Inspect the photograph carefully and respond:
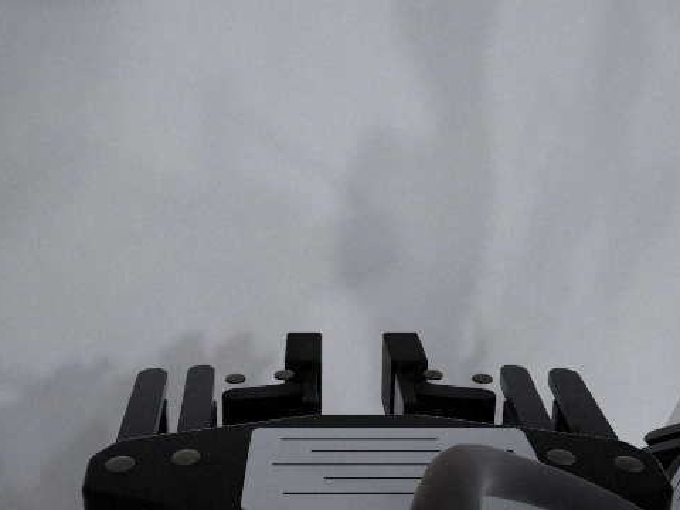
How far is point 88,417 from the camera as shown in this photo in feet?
0.68

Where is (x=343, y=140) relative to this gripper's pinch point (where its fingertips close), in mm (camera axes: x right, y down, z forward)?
(-2, -67, 77)

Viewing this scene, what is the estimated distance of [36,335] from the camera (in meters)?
0.19

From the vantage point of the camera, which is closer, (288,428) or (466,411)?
(288,428)

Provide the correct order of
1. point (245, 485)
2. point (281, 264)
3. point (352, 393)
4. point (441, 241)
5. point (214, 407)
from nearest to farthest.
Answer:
1. point (245, 485)
2. point (214, 407)
3. point (281, 264)
4. point (352, 393)
5. point (441, 241)

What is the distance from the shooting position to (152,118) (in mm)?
205

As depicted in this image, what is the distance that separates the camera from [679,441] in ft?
0.91

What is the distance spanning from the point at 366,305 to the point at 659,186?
11.71 inches

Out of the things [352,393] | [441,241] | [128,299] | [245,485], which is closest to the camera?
[245,485]

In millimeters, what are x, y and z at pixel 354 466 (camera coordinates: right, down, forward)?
(2, 33, 119)

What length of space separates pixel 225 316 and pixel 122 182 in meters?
0.06

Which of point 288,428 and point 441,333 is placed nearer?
point 288,428

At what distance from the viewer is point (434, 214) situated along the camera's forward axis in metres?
0.32

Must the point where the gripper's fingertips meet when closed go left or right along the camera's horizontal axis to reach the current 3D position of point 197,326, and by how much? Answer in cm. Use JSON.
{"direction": "left", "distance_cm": 4.6}

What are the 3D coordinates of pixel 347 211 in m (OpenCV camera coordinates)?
(0.003, -0.015, 0.273)

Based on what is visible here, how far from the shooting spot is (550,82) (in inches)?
14.51

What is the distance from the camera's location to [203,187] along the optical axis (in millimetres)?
222

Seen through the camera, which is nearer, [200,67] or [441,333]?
[200,67]

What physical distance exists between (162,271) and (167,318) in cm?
1.4

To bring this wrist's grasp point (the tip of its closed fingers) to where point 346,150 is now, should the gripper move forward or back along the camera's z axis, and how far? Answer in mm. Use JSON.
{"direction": "forward", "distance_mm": 79}

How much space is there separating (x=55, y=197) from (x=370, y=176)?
0.405 ft

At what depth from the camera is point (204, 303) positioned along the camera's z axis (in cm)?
23.0

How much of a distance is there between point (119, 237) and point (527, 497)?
0.528ft

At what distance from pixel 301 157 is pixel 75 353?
96 mm

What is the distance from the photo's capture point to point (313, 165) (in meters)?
0.26

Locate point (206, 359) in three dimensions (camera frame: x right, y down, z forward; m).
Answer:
(-0.041, 0.032, 0.235)

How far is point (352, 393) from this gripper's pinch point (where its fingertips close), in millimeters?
110
